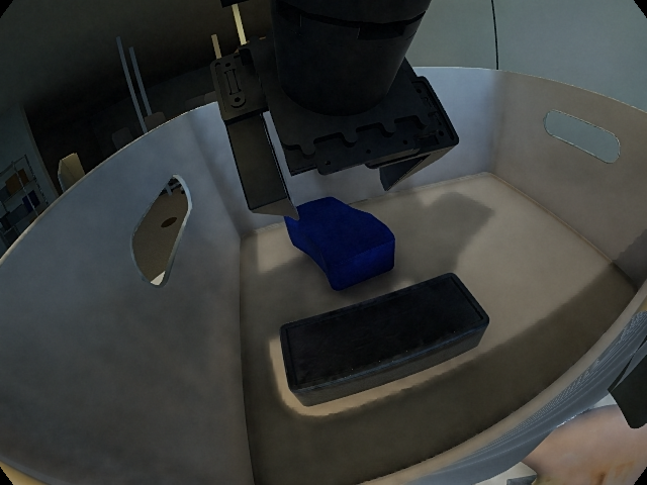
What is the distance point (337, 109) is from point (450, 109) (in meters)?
0.251

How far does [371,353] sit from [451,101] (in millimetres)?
299

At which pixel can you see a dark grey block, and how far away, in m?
(399,347), 0.141 m

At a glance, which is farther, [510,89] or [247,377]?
[510,89]

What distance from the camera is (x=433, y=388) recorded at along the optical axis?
140mm

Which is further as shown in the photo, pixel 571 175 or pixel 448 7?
pixel 448 7

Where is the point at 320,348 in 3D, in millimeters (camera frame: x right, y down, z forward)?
(-1, 61, 150)

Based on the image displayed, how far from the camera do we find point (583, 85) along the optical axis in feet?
1.147

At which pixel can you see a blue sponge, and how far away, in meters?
(337, 229), 0.236 meters

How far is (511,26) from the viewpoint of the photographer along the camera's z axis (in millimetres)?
441

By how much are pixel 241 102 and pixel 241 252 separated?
0.181 metres

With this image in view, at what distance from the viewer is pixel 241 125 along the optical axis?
0.136m

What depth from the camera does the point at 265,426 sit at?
0.137 metres

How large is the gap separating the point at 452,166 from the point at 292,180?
0.212 meters

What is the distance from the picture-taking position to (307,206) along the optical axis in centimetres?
27.8

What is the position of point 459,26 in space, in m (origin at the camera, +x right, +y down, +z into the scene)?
(0.430, -0.683, 0.590)

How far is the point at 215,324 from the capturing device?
15.7cm

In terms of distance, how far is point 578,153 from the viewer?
0.183 meters

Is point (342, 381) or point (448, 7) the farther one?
point (448, 7)
